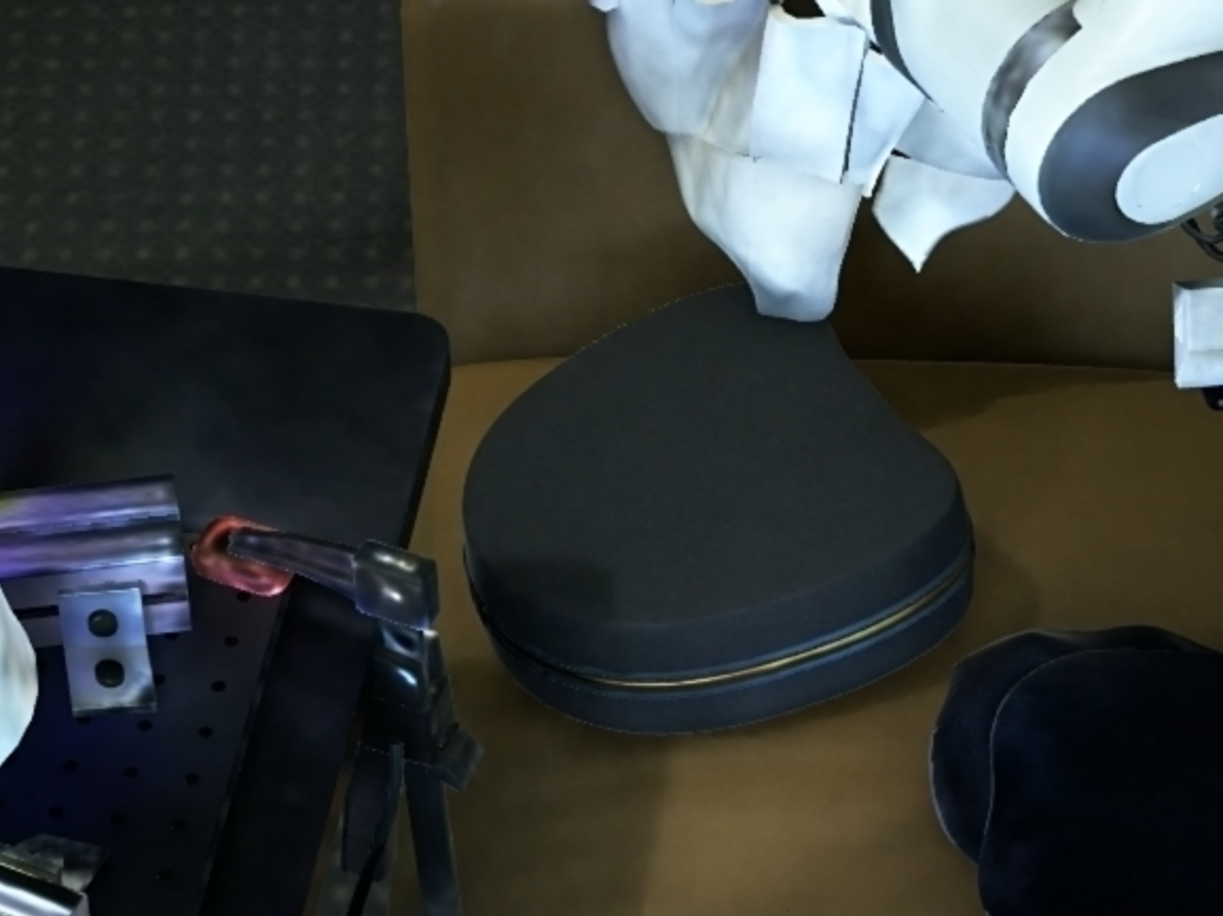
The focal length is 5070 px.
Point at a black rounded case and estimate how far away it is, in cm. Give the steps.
Pixel: (783, 521)
Endpoints: (478, 614), (918, 431)
Span in the image = √((918 − 478)² + (614 − 431)²) = 477 px
Actual span ≈ 22.9 cm
Distance from the camera = focal length × actual span / span in the image = 5070 × 22.9 / 477 = 243.4 cm
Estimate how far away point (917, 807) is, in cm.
238.6
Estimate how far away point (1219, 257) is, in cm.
222.4
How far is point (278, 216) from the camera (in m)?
3.389
